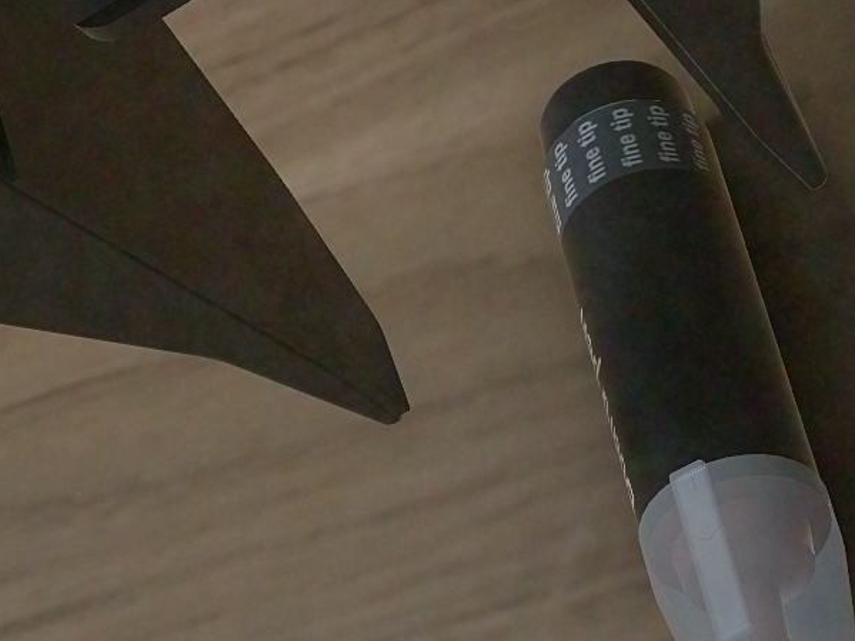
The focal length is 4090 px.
* **the black marker @ (x=648, y=164) - width:** 19 mm
